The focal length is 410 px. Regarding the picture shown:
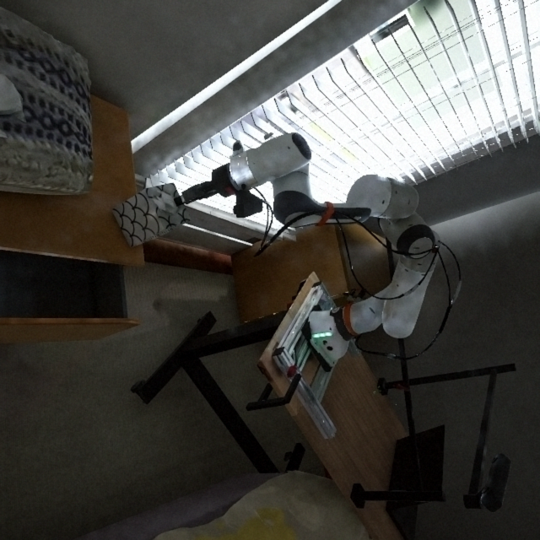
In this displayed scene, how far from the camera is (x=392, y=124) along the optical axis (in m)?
1.338

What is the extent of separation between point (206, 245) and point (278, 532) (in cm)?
156.0

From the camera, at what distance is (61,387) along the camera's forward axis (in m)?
1.584

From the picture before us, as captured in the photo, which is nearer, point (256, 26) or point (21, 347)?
point (256, 26)

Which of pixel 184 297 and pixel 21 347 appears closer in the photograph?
pixel 21 347

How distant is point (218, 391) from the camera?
2.043m

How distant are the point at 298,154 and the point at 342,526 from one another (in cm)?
134.6

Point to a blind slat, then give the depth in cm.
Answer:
(317, 83), 112.8 cm

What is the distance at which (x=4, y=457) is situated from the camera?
4.508 feet

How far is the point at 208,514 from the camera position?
141.2 cm

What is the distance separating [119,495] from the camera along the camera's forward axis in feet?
5.337

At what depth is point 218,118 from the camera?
4.194 feet

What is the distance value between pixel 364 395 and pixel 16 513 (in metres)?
1.377

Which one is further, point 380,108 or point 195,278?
point 195,278

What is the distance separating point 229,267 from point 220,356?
0.596 meters

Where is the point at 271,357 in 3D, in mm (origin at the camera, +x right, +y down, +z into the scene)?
(4, 296, 1385)

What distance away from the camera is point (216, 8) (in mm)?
966

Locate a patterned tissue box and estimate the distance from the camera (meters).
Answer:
(143, 229), 1.019 meters

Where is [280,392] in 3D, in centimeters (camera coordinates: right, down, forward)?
(3.6, 41.4, 137.6)
